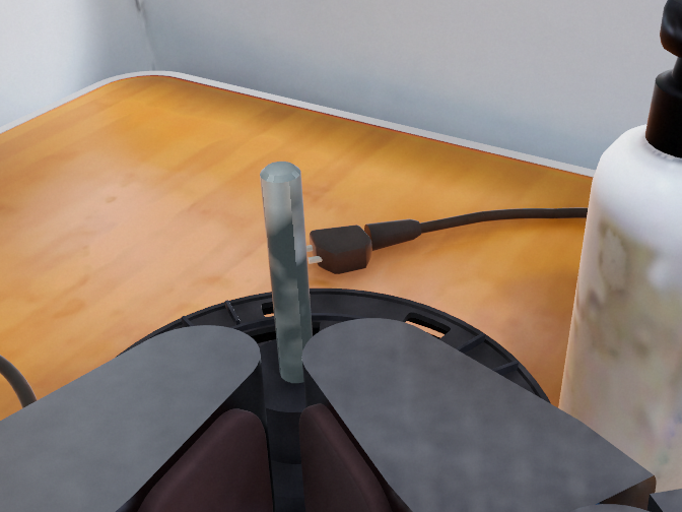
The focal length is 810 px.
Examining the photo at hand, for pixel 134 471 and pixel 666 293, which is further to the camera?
pixel 666 293

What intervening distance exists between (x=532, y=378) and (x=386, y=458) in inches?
4.77

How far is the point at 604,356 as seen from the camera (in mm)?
244

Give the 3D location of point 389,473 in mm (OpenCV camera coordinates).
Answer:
(6, 26, 98)

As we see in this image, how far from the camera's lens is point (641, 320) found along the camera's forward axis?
22.9 centimetres

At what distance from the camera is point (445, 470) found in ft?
0.323

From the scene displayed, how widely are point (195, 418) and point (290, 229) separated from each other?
0.057m

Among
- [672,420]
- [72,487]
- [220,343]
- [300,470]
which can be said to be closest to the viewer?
[72,487]

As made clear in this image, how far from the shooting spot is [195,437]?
0.108 meters

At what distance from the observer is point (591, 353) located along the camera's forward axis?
9.79 inches

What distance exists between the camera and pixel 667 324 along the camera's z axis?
0.226 m

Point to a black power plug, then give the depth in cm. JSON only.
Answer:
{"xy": [341, 243], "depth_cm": 40.4}

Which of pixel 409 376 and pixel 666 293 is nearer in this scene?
pixel 409 376

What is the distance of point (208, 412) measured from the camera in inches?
4.38

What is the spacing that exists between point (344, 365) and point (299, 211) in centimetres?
4.7

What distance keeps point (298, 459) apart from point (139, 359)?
67 millimetres

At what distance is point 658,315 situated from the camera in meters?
0.225

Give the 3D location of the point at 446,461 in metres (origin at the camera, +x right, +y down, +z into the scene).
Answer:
(0.013, 0.025, 0.100)
